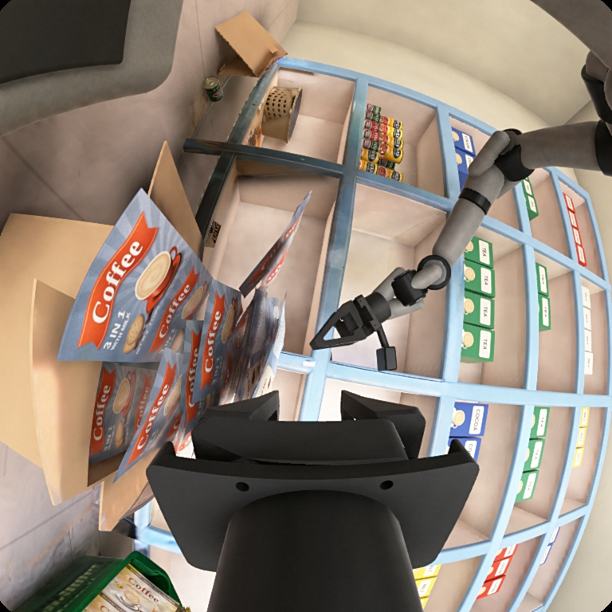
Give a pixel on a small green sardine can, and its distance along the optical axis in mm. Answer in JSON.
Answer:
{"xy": [213, 90], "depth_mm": 702}

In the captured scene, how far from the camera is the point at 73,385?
0.181m

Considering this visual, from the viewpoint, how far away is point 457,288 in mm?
746

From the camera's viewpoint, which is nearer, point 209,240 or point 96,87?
point 96,87

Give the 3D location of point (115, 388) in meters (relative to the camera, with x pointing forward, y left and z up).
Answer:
(0.281, 0.220, -0.096)

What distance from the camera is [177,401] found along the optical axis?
11.50 inches

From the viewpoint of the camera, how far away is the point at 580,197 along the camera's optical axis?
3.444 feet

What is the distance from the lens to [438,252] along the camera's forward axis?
1.584ft

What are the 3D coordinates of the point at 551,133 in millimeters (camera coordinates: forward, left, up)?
(285, -385, 270)

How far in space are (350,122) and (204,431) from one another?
3.306 ft

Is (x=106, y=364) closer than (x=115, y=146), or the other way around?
(x=106, y=364)

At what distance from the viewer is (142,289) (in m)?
0.228

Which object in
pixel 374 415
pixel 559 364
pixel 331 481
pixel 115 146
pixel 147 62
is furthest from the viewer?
pixel 559 364

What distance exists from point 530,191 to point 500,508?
129.6 centimetres

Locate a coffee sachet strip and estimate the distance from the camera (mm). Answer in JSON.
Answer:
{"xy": [263, 387], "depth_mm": 246}

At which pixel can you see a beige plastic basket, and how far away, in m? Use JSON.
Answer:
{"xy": [286, 102], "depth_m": 0.905}

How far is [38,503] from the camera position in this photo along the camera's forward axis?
11.67 inches

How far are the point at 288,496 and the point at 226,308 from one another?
0.933 feet

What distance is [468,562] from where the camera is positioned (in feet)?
2.128

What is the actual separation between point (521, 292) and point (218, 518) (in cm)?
112.5
